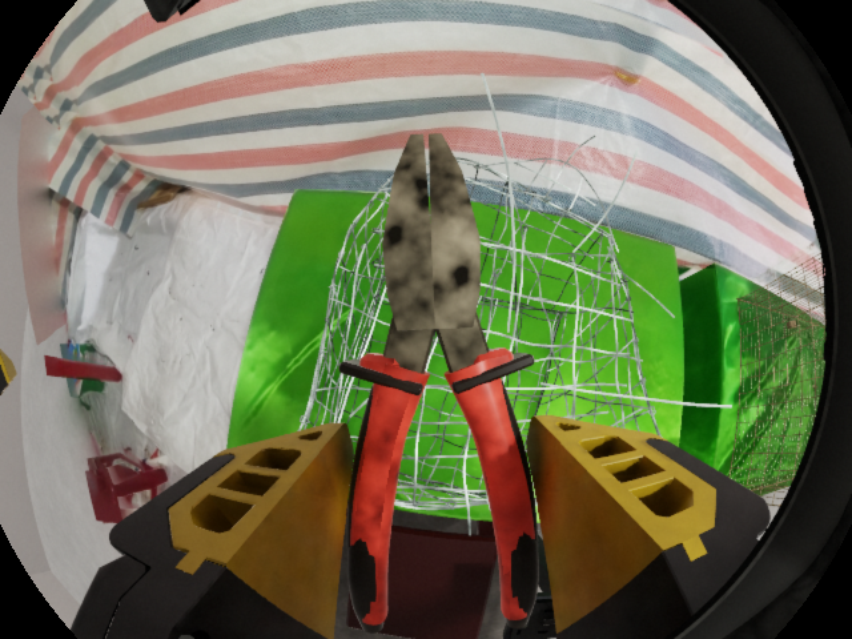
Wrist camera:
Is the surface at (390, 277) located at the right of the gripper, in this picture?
No.
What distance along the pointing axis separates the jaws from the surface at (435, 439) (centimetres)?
20.0 centimetres.
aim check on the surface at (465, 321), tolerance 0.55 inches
No.
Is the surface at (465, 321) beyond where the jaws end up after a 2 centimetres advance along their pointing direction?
No.
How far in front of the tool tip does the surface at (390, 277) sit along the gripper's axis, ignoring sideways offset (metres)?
0.014 metres.
